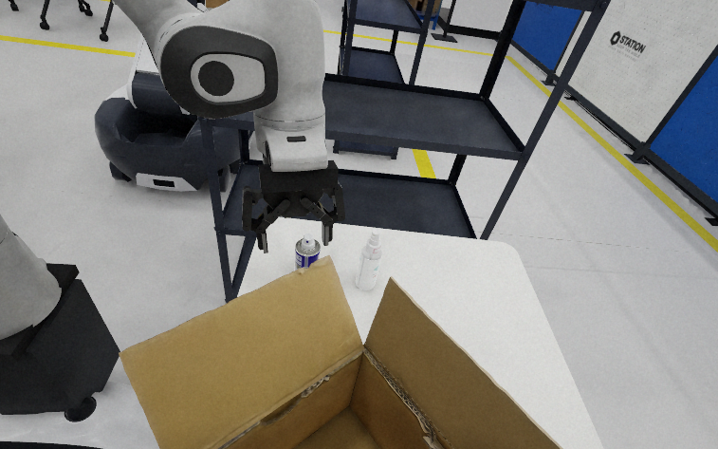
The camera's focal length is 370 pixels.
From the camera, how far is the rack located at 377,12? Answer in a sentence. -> Looking through the camera, the rack located at 377,12 is about 1.99 m away.
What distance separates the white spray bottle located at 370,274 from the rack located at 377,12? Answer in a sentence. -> A straight line from the white spray bottle located at 370,274 to the rack located at 377,12 would be 1.81 m long.
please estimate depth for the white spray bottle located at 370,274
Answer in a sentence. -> The range from the camera to the white spray bottle located at 370,274 is 0.68 m.
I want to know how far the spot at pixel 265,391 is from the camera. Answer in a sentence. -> From the lens, the spot at pixel 265,391 is about 0.38 m away.
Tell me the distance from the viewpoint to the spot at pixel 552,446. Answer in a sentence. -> The spot at pixel 552,446 lies at roughly 0.28 m from the camera.
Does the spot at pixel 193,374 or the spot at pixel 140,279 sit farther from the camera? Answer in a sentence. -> Out of the spot at pixel 193,374 and the spot at pixel 140,279, the one further from the camera is the spot at pixel 140,279.
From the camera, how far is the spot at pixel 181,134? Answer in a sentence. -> The depth of the spot at pixel 181,134 is 1.89 m.
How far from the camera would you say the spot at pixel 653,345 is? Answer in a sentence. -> The camera is separated from the spot at pixel 653,345 by 1.46 m.
